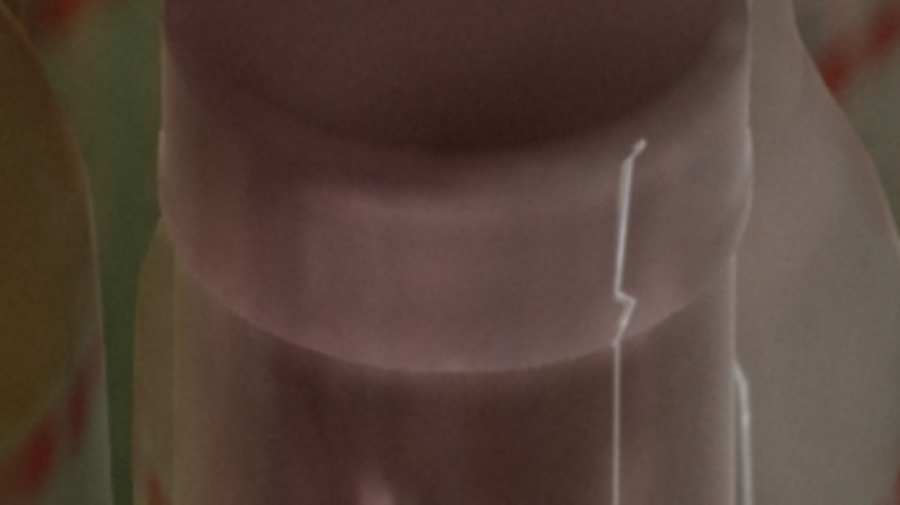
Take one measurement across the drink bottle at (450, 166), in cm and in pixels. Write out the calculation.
Real size ≈ 4.0 cm
Edges: (159, 166), (753, 166)
Apparent size = 753 − 159 = 594 px
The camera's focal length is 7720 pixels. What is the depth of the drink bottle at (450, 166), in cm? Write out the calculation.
Distance = focal length × real size ÷ apparent size = 7720 × 4.0 ÷ 594 = 52.0 cm
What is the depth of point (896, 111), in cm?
67.5
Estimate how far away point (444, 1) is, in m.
0.52
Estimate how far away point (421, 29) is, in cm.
51.2
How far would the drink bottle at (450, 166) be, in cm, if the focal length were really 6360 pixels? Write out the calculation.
Distance = focal length × real size ÷ apparent size = 6360 × 4.0 ÷ 594 = 42.8 cm
